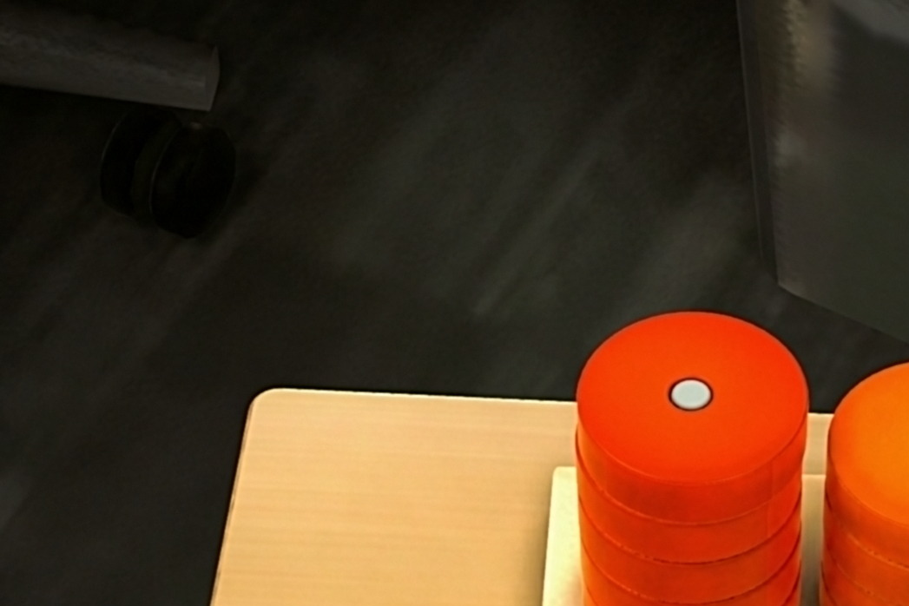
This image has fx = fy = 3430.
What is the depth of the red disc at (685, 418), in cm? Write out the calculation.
True size ≈ 3.7 cm
Endpoints: (577, 418), (808, 418)
Size in pixels = 808 - 577 = 231 px
Distance from the camera = focal length · true size / size in pixels = 3430 · 3.7 / 231 = 54.9 cm
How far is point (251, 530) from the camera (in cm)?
61.8
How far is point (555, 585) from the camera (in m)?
0.593
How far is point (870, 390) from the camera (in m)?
0.565
